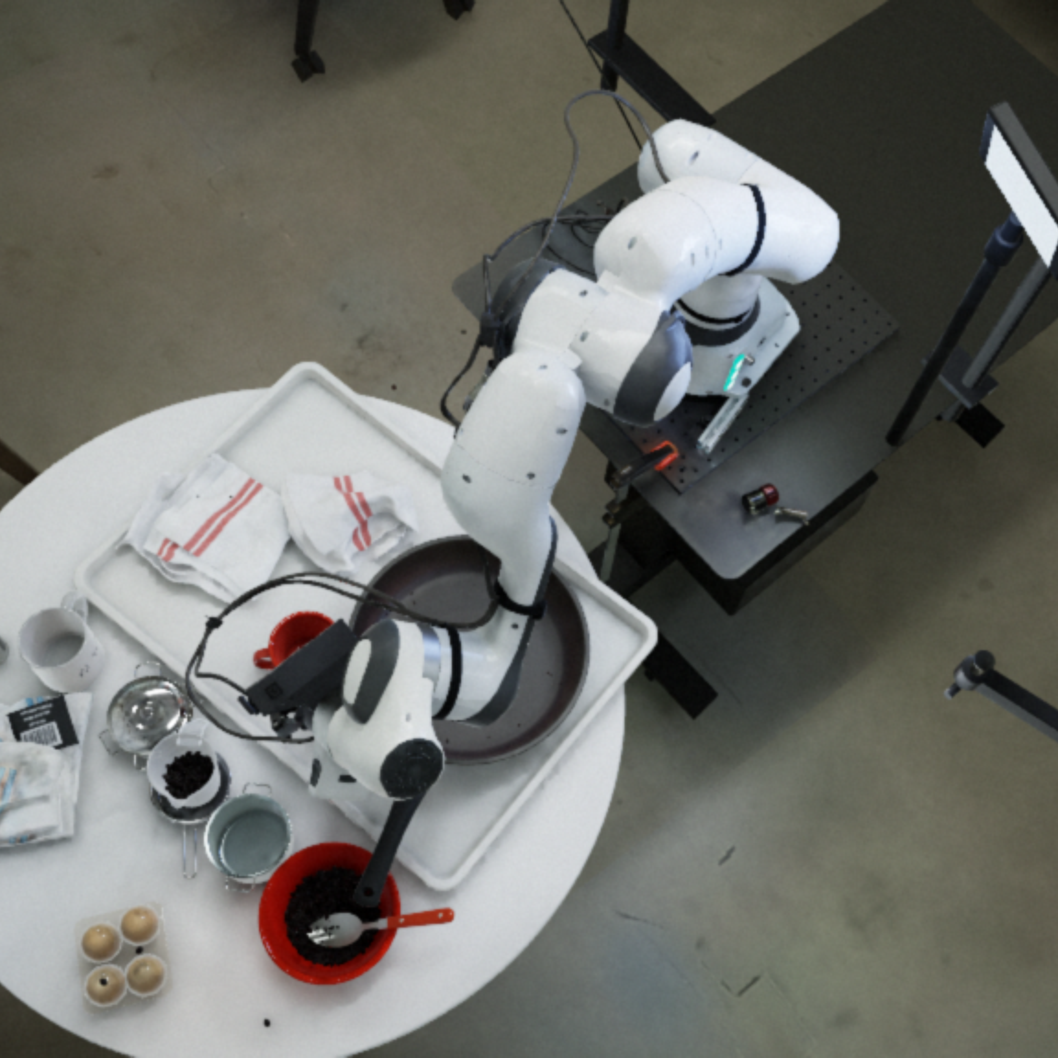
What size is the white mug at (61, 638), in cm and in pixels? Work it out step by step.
True size ~ 11.5 cm
Opposite edges: (42, 609), (91, 684)
Size in the image = sqrt((91 - 42)**2 + (684 - 609)**2) = 90 px
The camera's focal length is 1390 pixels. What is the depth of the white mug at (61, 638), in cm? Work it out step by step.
Depth = focal length * true size / size in the image = 1390 * 11.5 / 90 = 177.6 cm
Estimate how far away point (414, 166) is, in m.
3.069
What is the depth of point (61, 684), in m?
1.734
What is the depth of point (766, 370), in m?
1.926
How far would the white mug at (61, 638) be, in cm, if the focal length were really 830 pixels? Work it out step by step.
Depth = focal length * true size / size in the image = 830 * 11.5 / 90 = 106.1 cm
